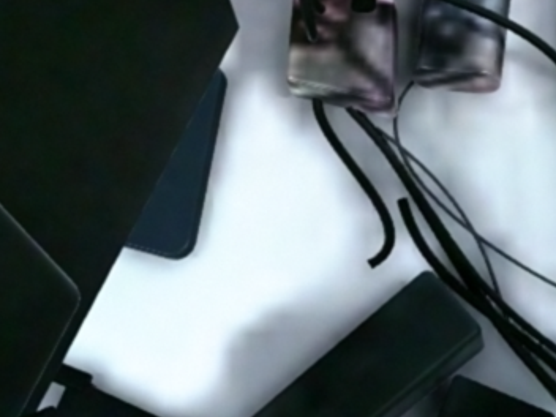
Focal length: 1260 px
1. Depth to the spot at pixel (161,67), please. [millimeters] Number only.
551
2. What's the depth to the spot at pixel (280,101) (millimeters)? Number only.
759
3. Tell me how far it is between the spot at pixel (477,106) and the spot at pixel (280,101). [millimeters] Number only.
116
